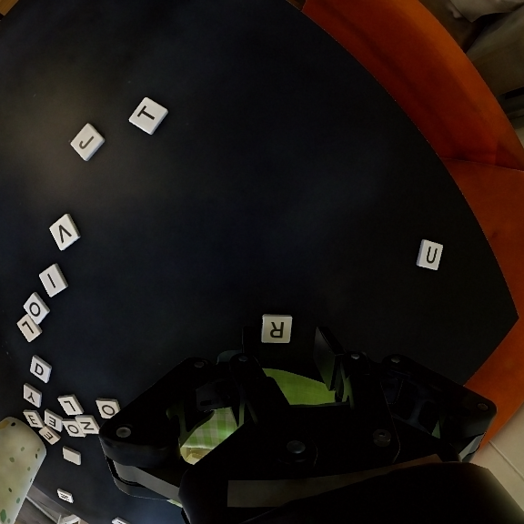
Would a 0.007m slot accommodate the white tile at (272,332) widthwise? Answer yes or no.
no
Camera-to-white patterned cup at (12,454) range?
about 0.165m
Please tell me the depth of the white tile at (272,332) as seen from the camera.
about 0.183m
